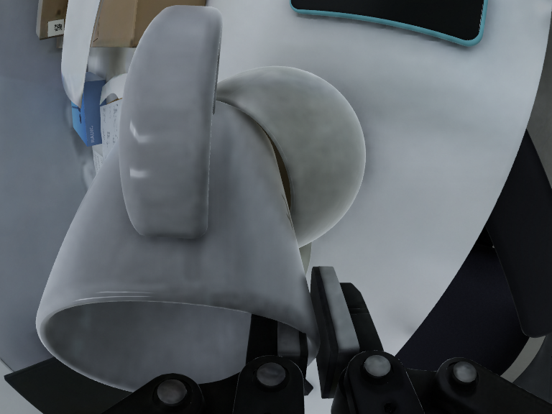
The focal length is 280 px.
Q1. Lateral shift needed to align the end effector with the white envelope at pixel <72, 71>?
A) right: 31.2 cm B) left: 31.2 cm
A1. B

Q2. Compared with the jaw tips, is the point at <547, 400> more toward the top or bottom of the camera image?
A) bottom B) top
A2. A

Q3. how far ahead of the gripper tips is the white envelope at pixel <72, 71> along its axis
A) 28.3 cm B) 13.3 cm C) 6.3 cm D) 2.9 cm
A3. A

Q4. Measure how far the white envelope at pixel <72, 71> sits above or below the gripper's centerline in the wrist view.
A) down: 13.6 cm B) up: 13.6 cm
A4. B

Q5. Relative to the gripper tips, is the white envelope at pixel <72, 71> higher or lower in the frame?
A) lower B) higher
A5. B

